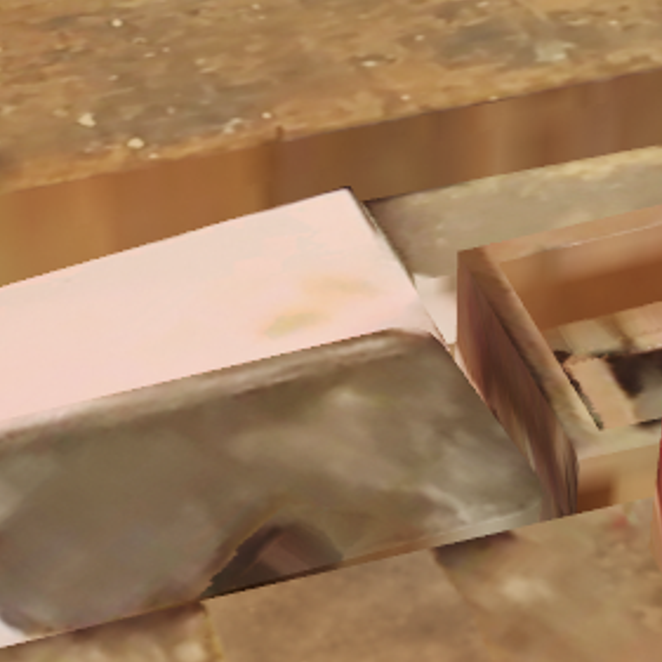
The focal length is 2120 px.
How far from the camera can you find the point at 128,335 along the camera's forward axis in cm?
70.3

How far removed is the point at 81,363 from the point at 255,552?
0.11 m

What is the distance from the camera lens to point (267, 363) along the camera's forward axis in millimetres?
674

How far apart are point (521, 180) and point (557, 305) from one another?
82mm

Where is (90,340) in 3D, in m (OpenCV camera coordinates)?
(-0.079, 0.003, 0.702)

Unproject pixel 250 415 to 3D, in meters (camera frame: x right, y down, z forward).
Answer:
(-0.025, 0.026, 0.657)

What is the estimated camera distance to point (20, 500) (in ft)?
2.06

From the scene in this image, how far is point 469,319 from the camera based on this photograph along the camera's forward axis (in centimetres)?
69.0

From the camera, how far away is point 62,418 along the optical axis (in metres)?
0.65

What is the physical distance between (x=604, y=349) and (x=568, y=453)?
0.278 ft

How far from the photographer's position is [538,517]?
641mm

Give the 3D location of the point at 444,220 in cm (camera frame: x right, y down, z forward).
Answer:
(4.0, -3.9, 75.3)

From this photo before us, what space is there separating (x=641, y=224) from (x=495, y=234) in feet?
0.22

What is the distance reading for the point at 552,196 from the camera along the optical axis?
0.76 metres

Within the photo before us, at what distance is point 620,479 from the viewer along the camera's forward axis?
623 mm

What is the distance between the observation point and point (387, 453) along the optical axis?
647mm
